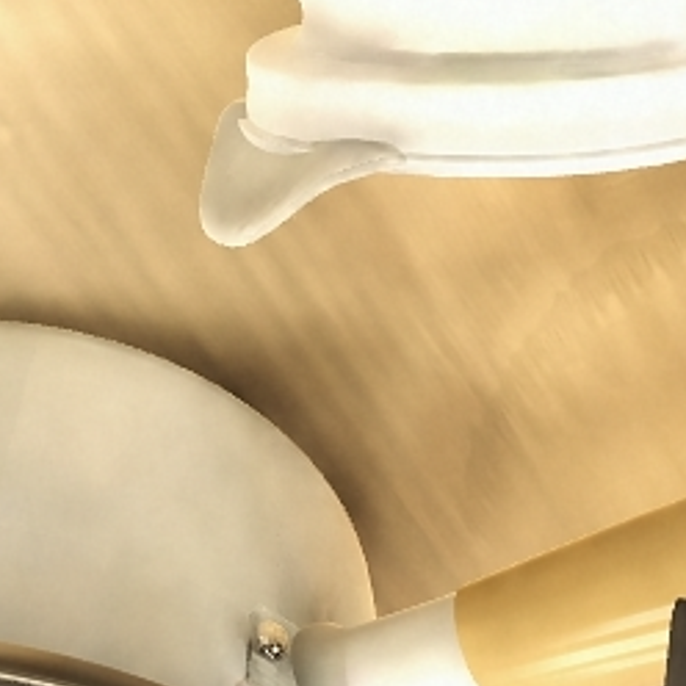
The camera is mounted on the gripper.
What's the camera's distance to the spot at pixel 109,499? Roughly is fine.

8 inches

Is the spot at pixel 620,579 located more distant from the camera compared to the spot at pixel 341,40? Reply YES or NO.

YES

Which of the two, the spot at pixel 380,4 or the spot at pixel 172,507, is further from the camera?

the spot at pixel 172,507

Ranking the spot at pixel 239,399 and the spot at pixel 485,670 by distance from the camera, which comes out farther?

the spot at pixel 239,399

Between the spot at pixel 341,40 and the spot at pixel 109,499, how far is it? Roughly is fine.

3 inches

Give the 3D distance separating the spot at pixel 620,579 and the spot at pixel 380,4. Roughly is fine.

3 inches

